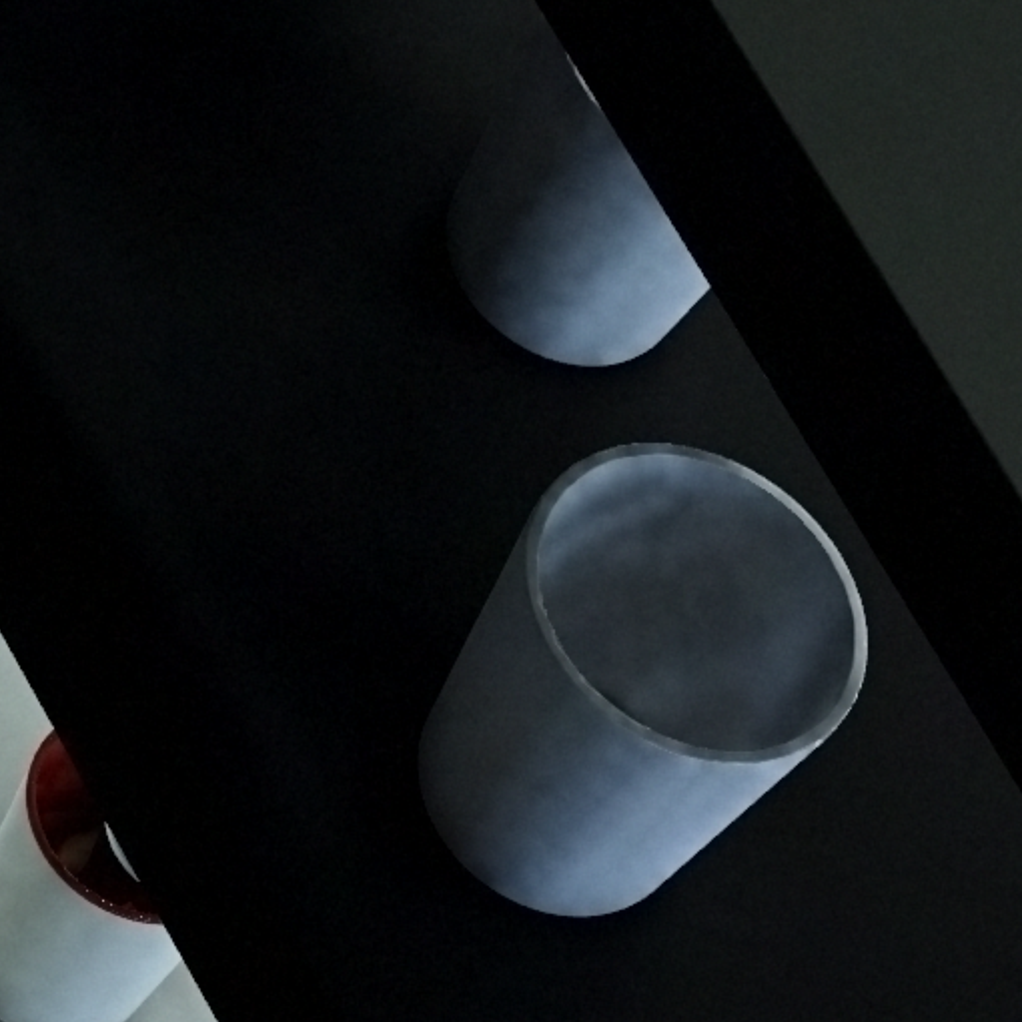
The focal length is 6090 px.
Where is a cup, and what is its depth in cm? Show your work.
Position in the image: (626, 648)
Opposite edges: (450, 849), (796, 503)
Size in the image = sqrt((796 - 450)**2 + (849 - 503)**2) = 489 px
Real size ~ 12.1 cm
Depth = focal length * real size / size in the image = 6090 * 12.1 / 489 = 150.7 cm
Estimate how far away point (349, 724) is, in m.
1.517
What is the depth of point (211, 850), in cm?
154.1
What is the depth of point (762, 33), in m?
1.252
